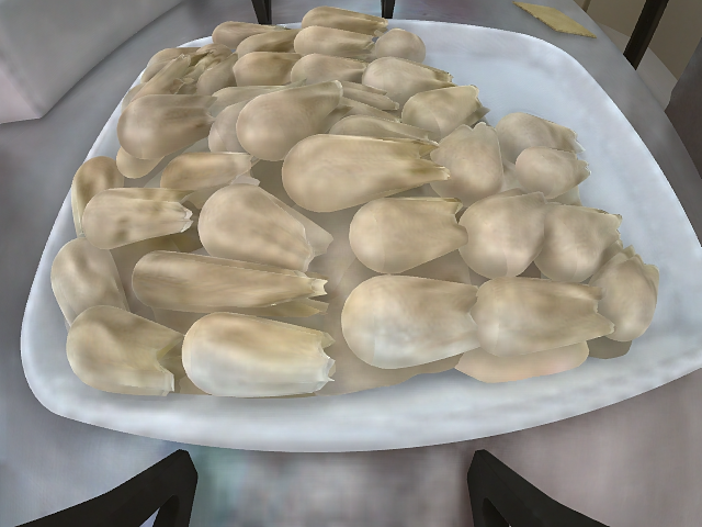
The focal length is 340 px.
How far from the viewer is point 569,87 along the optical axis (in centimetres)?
17.9

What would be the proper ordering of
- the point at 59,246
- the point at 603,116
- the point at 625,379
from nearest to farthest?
the point at 625,379
the point at 59,246
the point at 603,116

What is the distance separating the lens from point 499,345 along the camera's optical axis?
0.277ft

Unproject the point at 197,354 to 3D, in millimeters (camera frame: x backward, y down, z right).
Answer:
(-78, 23, -39)

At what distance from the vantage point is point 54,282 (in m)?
0.093

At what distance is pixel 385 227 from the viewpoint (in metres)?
0.093

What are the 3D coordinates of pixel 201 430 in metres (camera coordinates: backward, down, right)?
(-0.078, 0.046, -0.041)

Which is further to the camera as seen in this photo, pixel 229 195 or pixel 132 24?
pixel 132 24

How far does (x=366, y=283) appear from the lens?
0.088m

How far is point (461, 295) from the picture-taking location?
0.089 m

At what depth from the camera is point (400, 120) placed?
0.464 ft

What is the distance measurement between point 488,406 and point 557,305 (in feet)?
0.115

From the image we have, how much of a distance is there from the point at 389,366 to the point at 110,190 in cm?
11.0

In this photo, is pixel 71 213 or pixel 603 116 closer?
pixel 71 213

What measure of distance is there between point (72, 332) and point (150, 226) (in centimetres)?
4.4

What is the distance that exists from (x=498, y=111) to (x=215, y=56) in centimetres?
16.6

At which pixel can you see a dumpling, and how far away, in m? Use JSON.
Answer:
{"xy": [623, 287], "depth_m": 0.084}

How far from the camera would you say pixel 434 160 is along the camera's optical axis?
0.120m
